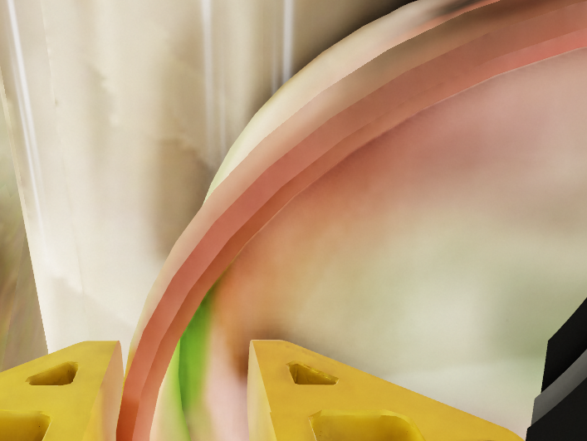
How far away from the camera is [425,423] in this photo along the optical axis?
3.26 inches

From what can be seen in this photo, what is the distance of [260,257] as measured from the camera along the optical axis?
10.2 centimetres

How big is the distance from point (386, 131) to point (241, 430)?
0.166 feet

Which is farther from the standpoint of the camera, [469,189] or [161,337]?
[469,189]

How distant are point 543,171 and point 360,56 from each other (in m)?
0.028

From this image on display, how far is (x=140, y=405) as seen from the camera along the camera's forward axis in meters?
0.085

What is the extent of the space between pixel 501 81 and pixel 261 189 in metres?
0.036

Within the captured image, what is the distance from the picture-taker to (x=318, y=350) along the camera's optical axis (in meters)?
0.111

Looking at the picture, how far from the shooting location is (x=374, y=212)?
0.101m

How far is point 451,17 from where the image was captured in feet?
0.294

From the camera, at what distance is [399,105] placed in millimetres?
72

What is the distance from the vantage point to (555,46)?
7.2cm

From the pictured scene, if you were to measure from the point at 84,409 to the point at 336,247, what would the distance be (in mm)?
39

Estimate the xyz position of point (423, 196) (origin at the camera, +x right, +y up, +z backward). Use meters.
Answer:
(0.016, 0.003, -0.101)

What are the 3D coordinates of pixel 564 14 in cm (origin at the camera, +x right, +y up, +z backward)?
(2.3, 1.7, -7.1)

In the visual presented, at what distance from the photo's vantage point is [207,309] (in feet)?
0.343

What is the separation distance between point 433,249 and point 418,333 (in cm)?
1.4

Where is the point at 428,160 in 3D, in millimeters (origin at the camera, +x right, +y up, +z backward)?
(16, 7, -99)

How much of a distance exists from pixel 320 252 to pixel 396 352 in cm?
2.1
